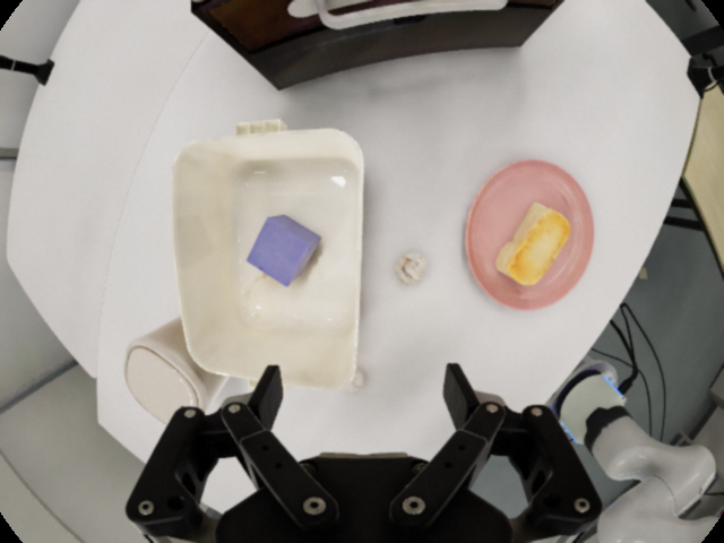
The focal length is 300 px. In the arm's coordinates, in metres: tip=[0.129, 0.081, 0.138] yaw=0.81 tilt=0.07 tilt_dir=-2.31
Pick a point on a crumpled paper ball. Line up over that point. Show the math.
Crumpled paper ball: at (413, 268)
Going straight down, the gripper lands at: (375, 271)
Gap right in the picture ~ 0.046 m
Gap up in the picture ~ 0.012 m
Picture right, in the arm's axes = (cos(yaw), sin(yaw)) = (cos(0.81), sin(0.81)) = (0.689, 0.724)
Picture up, in the arm's axes = (-sin(yaw), cos(yaw)) = (-0.724, 0.689)
Move = gap right * picture right + gap up * picture up = 0.046 * (0.689, 0.724) + 0.012 * (-0.724, 0.689) = (0.023, 0.042) m
Target = tip + move = (0.129, 0.081) + (0.023, 0.042) = (0.152, 0.123) m
Distance to move = sqrt(0.023**2 + 0.042**2) = 0.048 m
Lined up before moving (within 0.02 m)? 0.048 >= 0.02, so no
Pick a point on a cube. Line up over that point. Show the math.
Cube: at (291, 239)
Going straight down, the gripper lands at: (375, 271)
Gap right in the picture ~ -0.091 m
Gap up in the picture ~ 0.050 m
Picture right, in the arm's axes = (cos(yaw), sin(yaw)) = (cos(0.81), sin(0.81)) = (0.689, 0.724)
Picture up, in the arm's axes = (-sin(yaw), cos(yaw)) = (-0.724, 0.689)
Move = gap right * picture right + gap up * picture up = -0.091 * (0.689, 0.724) + 0.050 * (-0.724, 0.689) = (-0.099, -0.031) m
Target = tip + move = (0.129, 0.081) + (-0.099, -0.031) = (0.030, 0.050) m
Distance to move = sqrt((-0.099)**2 + (-0.031)**2) = 0.104 m
Lined up before moving (within 0.02 m)? 0.104 >= 0.02, so no
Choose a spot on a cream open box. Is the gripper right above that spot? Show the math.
Cream open box: at (216, 233)
Going straight down, the gripper lands at: (375, 271)
Gap right in the picture ~ -0.192 m
Gap up in the picture ~ 0.056 m
Picture right, in the arm's axes = (cos(yaw), sin(yaw)) = (cos(0.81), sin(0.81)) = (0.689, 0.724)
Picture up, in the arm's axes = (-sin(yaw), cos(yaw)) = (-0.724, 0.689)
Move = gap right * picture right + gap up * picture up = -0.192 * (0.689, 0.724) + 0.056 * (-0.724, 0.689) = (-0.173, -0.100) m
Target = tip + move = (0.129, 0.081) + (-0.173, -0.100) = (-0.044, -0.019) m
Distance to move = sqrt((-0.173)**2 + (-0.100)**2) = 0.200 m
Lined up (within 0.02 m)? 0.200 >= 0.02, so no
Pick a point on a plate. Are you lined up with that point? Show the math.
Plate: at (549, 186)
Going straight down, the gripper lands at: (375, 271)
Gap right in the picture ~ 0.234 m
Gap up in the picture ~ 0.124 m
Picture right, in the arm's axes = (cos(yaw), sin(yaw)) = (cos(0.81), sin(0.81)) = (0.689, 0.724)
Picture up, in the arm's axes = (-sin(yaw), cos(yaw)) = (-0.724, 0.689)
Move = gap right * picture right + gap up * picture up = 0.234 * (0.689, 0.724) + 0.124 * (-0.724, 0.689) = (0.071, 0.255) m
Target = tip + move = (0.129, 0.081) + (0.071, 0.255) = (0.200, 0.336) m
Distance to move = sqrt(0.071**2 + 0.255**2) = 0.265 m
Lined up (within 0.02 m)? 0.265 >= 0.02, so no
